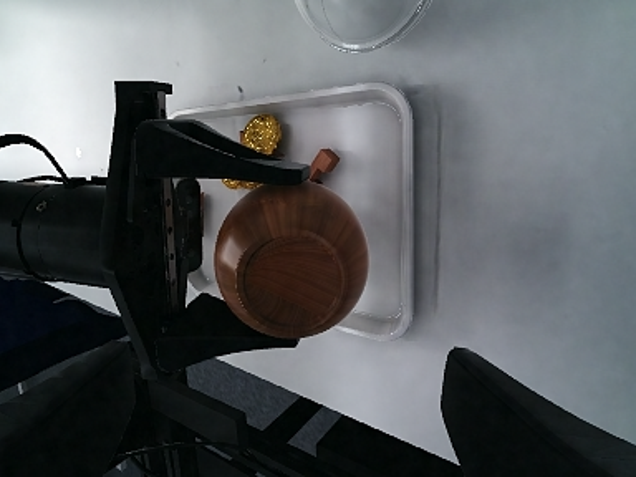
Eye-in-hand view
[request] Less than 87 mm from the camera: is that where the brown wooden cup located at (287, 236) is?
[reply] Nope.
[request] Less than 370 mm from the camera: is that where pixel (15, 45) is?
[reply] Nope.
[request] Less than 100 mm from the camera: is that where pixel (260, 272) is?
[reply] Nope.
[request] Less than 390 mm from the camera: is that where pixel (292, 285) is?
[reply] Yep.
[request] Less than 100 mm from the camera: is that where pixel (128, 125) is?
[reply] Nope.
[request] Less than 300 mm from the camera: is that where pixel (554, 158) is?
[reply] Yep.
